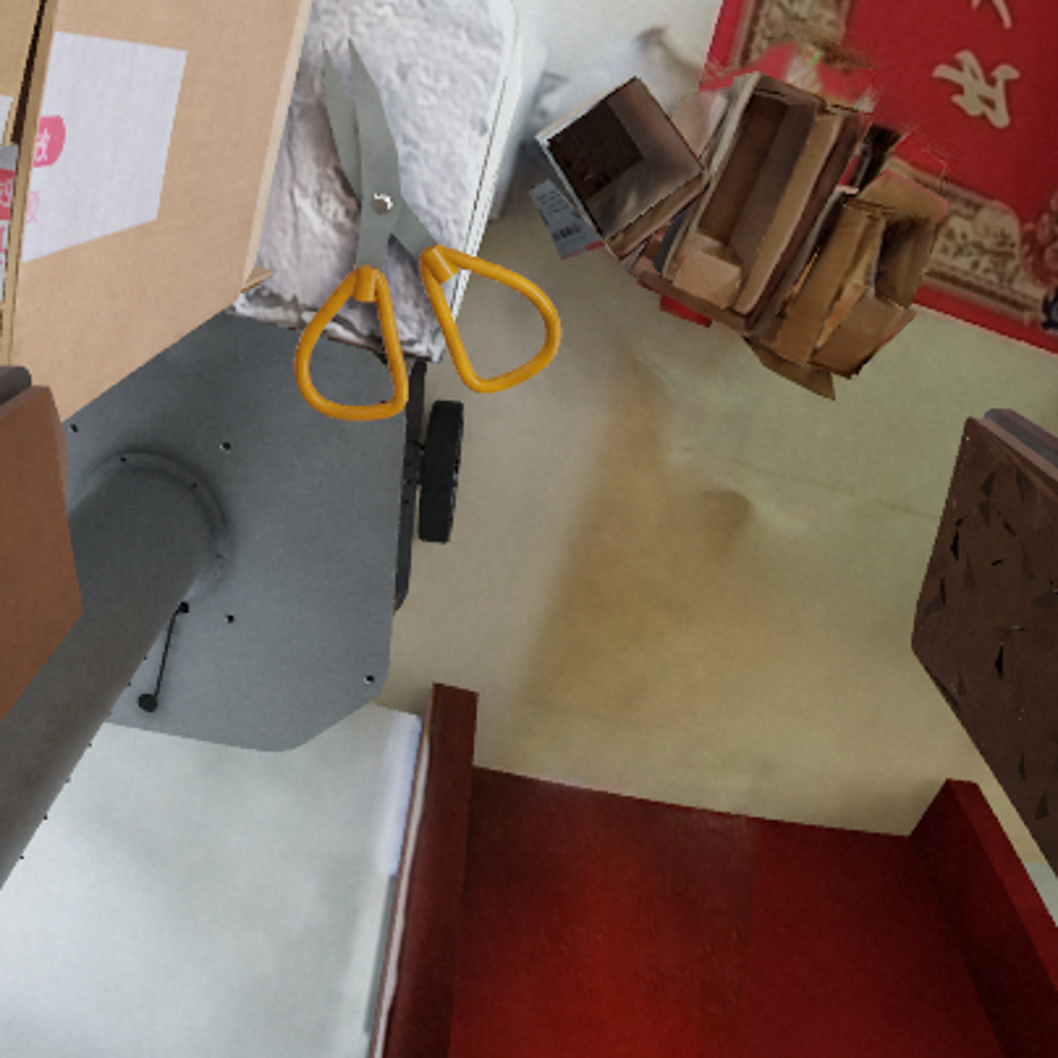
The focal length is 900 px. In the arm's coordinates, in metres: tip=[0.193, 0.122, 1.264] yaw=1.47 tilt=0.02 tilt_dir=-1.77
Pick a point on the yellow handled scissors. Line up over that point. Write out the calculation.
Yellow handled scissors: at (360, 127)
Where the gripper would land: (520, 150)
Error right in the image ≈ -0.072 m
Error up in the image ≈ 0.032 m
Image right, in the arm's axes = (cos(yaw), sin(yaw)) = (cos(1.47), sin(1.47)) = (0.101, 0.995)
Image up, in the arm's axes = (-sin(yaw), cos(yaw)) = (-0.995, 0.101)
Move = error right × image right + error up × image up = -0.072 × (0.101, 0.995) + 0.032 × (-0.995, 0.101) = (-0.039, -0.068) m
Goal = tip + move = (0.193, 0.122) + (-0.039, -0.068) = (0.154, 0.054) m
Distance to move = √((-0.039)² + (-0.068)²) = 0.078 m
Already lined up (within 0.02 m)? 0.078 ≥ 0.02, so no
